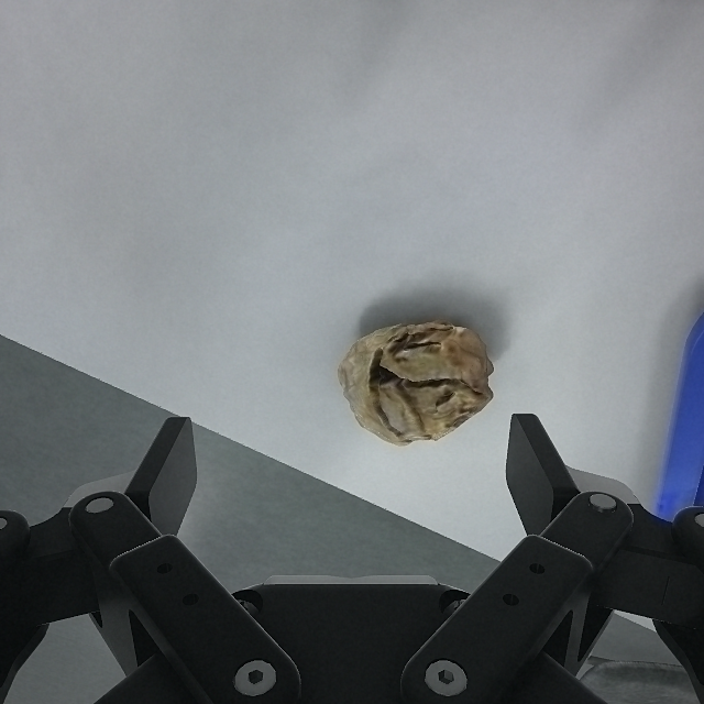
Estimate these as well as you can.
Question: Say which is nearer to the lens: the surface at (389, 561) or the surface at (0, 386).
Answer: The surface at (0, 386).

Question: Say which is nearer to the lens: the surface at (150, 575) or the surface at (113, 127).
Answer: The surface at (150, 575).

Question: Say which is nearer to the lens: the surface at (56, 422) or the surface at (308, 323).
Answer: The surface at (308, 323).

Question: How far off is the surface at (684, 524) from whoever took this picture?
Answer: Approximately 11.9 centimetres.

